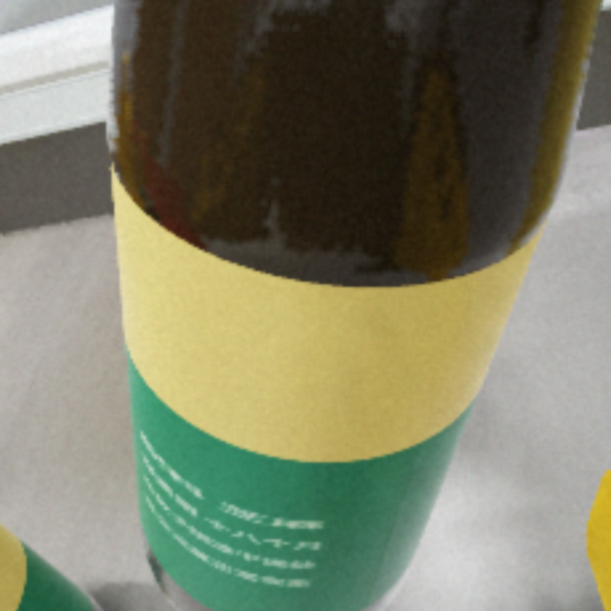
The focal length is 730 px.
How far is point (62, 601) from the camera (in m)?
0.292
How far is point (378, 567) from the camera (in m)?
0.130
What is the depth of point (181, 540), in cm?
12.8
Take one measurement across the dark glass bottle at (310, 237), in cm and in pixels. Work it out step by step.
True size: about 5.2 cm
Edges: (117, 223), (530, 255)
Apparent size = sqrt((530 - 117)^2 + (255 - 223)^2) = 414 px
